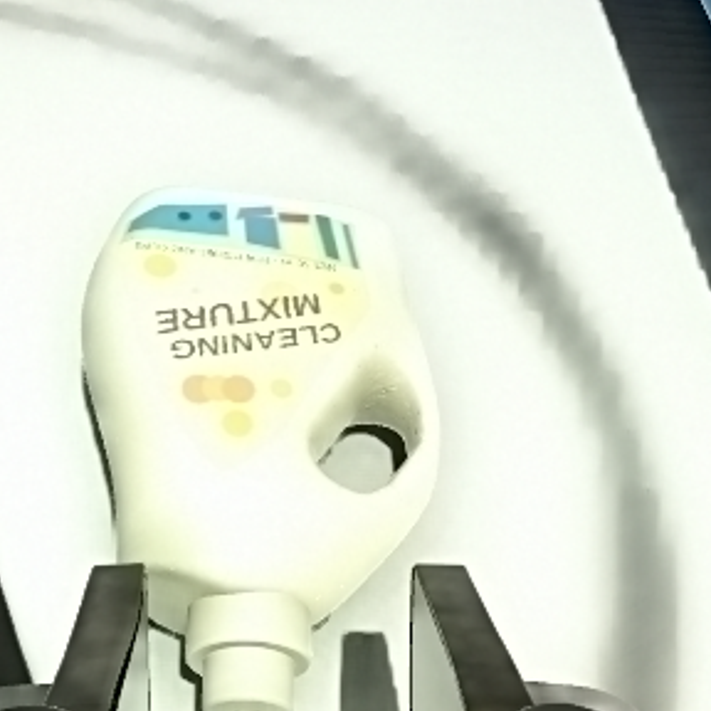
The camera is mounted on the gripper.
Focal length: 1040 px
1. What's the depth of pixel (161,196) in this frame?
195 mm
2. What's the depth of pixel (107,28) in this frame?
270 mm
3. What's the depth of pixel (628,571) in this frame?
200 mm
4. What's the depth of pixel (144,408) in this frame?
168 mm
5. What's the depth of pixel (90,53) in this frame?
263 mm
6. What's the depth of pixel (430,223) in this frame?
246 mm
7. Say the depth of pixel (524,494).
205 mm
